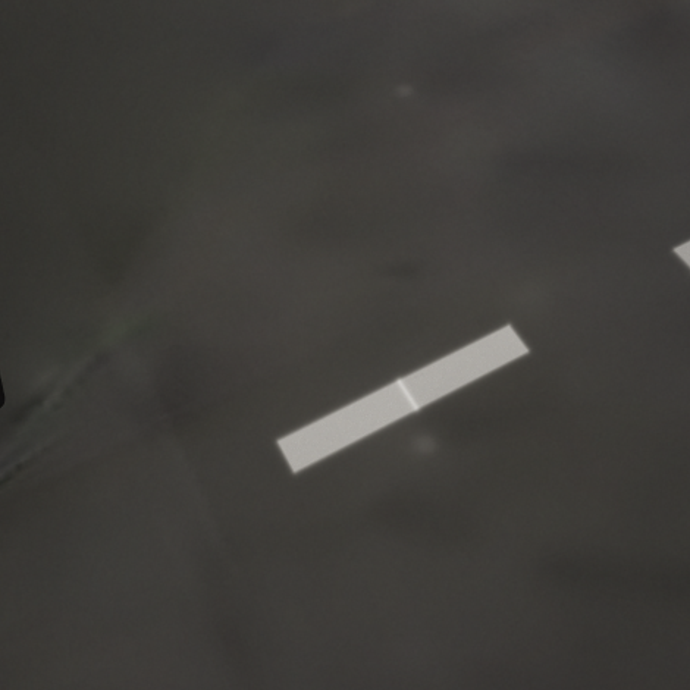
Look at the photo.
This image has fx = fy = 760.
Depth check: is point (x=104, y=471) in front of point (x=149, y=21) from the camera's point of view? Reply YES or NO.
YES

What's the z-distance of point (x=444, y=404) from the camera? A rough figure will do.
0.70 m

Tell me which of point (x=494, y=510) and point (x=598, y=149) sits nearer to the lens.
point (x=494, y=510)

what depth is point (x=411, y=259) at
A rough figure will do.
0.78 m

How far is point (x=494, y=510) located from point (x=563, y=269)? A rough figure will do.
0.27 m

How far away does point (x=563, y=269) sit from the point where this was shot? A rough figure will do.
0.77 m

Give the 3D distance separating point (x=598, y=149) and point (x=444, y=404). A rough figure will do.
0.37 m

